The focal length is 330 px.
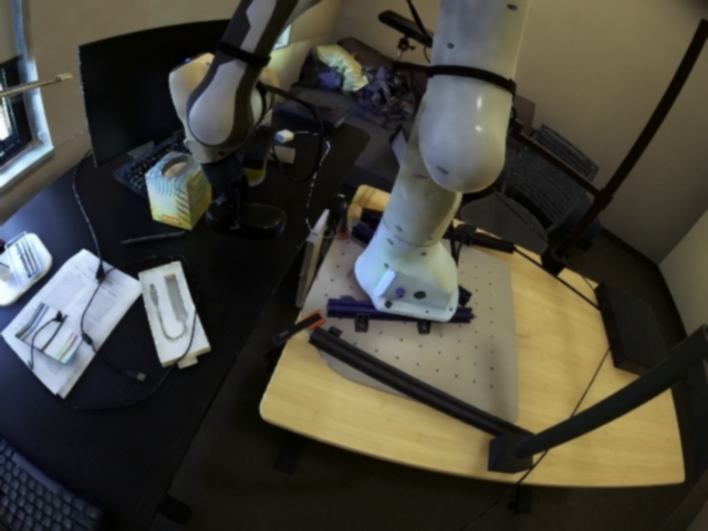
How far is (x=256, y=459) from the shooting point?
3.316ft

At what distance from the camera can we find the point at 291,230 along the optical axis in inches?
30.49

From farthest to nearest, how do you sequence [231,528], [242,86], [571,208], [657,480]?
[571,208], [231,528], [657,480], [242,86]

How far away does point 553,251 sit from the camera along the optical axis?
87.2 cm

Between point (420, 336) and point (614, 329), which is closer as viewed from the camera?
point (420, 336)

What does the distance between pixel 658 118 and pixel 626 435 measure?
77.9cm

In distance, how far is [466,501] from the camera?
3.438 ft

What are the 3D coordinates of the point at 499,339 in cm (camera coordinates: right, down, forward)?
(31.5, 15.9, 65.7)

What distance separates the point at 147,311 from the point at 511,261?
90.0 cm

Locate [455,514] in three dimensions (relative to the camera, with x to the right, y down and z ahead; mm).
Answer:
(400, 985, 1004)

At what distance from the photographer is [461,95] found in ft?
1.058

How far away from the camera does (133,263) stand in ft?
1.953

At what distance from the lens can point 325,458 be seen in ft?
3.537

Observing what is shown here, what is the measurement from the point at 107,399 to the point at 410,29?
957 mm

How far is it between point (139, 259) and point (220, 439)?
770mm

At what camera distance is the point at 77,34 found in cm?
57.5

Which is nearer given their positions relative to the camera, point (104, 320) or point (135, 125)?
point (104, 320)

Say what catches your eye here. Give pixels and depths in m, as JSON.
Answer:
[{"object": "white open box tray", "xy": [172, 300], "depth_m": 0.566}, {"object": "white printed papers", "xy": [70, 279], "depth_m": 0.516}, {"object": "glasses case", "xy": [258, 219], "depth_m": 0.636}]
